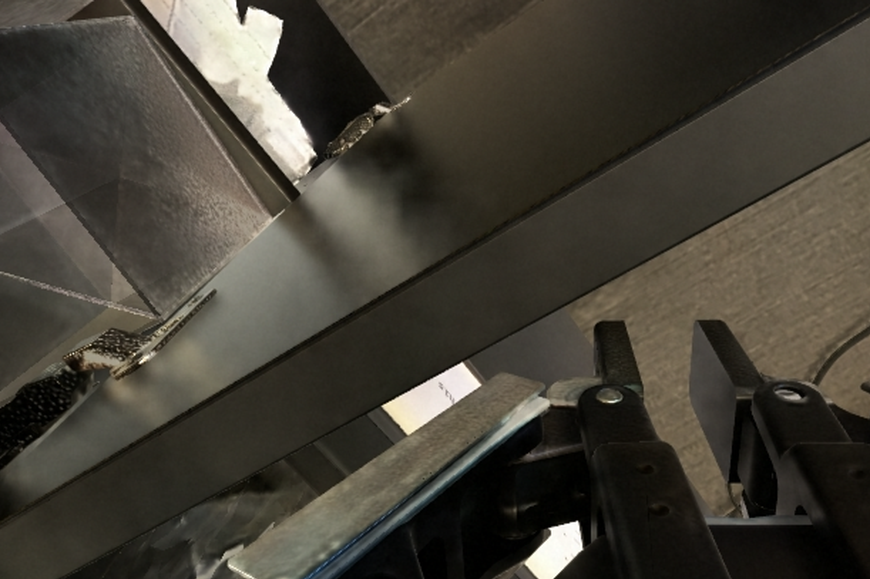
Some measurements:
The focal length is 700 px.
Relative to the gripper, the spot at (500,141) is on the left.
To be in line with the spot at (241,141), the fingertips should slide 0.223 meters to the left.
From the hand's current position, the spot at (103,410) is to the left.
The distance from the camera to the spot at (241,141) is 0.463 meters.
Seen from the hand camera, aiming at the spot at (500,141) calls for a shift up.
